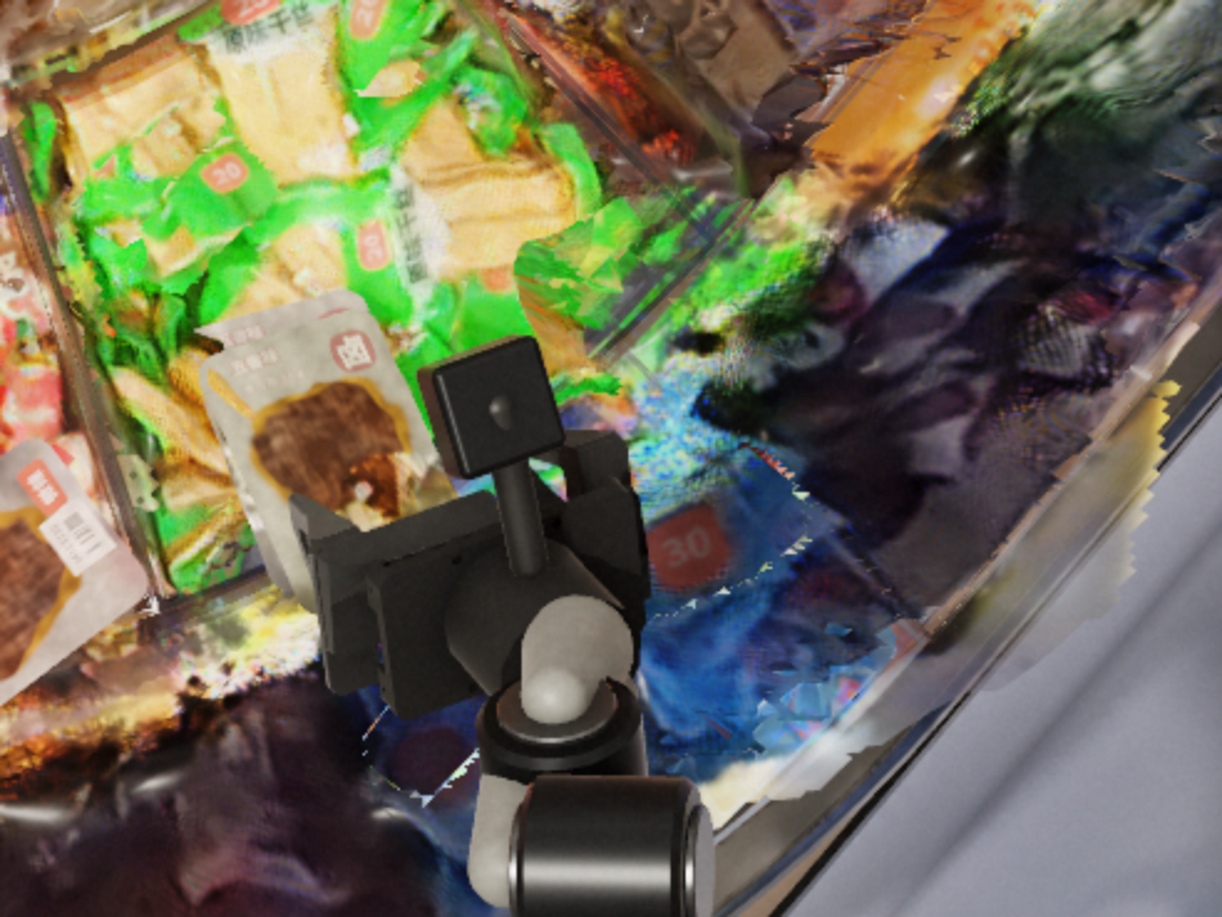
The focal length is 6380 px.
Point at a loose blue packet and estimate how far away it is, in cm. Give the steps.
Pixel: (731, 528)
Opposite edges: (683, 481), (739, 586)
Apparent span = sqrt((739 - 683)^2 + (586 - 481)^2) = 119 px
Actual span: about 5.3 cm
Depth = focal length * actual span / apparent span = 6380 * 5.3 / 119 = 284.2 cm
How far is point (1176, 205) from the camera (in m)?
2.79
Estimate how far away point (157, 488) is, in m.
2.48
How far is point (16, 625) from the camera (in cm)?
243.8
